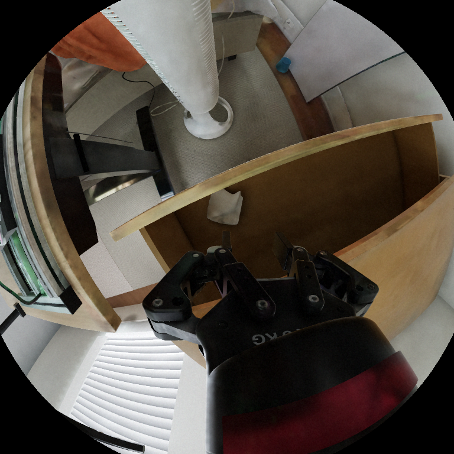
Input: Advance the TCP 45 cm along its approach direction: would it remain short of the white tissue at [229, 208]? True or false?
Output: False.
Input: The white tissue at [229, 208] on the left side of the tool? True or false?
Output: True.
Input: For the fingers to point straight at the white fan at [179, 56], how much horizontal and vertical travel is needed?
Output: Left: 10 cm and up: 27 cm.
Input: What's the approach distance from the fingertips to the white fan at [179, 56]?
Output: 12 cm.
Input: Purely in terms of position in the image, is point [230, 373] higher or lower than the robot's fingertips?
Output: Lower.
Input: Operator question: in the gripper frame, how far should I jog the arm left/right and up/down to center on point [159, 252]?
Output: Left: 13 cm and down: 6 cm.
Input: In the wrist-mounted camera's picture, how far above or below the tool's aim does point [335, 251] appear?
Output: Down: 15 cm.
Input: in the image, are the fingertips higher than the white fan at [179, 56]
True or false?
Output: False.
